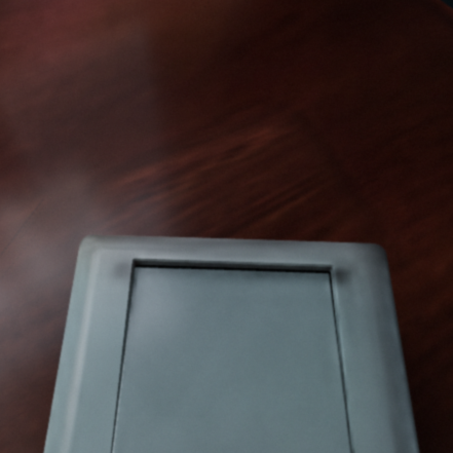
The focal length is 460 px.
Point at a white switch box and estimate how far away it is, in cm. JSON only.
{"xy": [286, 366], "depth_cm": 11.2}
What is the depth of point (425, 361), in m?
0.17
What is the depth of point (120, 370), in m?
0.11
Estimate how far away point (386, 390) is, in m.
0.11
